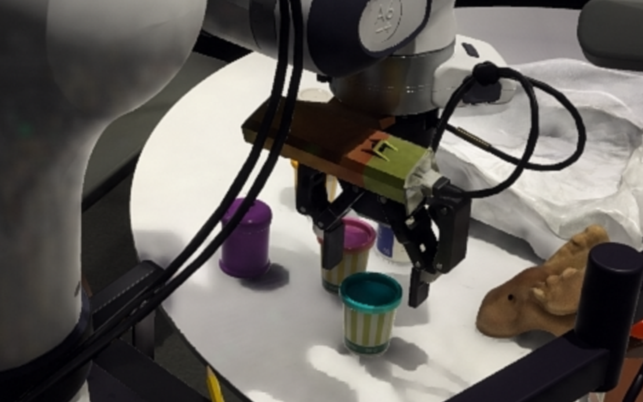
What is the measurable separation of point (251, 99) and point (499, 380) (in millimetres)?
928

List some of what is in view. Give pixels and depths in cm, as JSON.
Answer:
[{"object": "purple plastic container", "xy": [254, 251], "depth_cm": 108.9}, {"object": "teal-lidded modeling clay tub", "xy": [377, 331], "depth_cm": 99.7}]

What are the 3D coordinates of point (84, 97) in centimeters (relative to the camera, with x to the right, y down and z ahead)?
(-9.0, -3.9, 47.4)

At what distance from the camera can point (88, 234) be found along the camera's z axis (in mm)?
2494

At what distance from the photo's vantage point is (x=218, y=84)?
56.39 inches

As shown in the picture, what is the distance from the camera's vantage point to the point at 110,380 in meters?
0.879

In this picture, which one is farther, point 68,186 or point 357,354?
point 357,354

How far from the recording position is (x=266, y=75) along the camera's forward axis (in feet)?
4.795

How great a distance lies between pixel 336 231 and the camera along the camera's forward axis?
995mm

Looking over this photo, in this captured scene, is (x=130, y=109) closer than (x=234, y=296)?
Yes

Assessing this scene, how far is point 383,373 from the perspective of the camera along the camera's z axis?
0.997 m

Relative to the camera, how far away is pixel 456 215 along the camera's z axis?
35.57 inches

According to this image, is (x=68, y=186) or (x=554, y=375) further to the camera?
(x=68, y=186)

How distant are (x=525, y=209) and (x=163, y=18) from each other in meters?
0.695

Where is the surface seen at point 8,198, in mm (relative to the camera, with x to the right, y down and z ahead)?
(-134, -1, 536)

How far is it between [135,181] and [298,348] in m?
0.307

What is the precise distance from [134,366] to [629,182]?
1.662 ft

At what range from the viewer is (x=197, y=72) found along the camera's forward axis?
7.313 ft
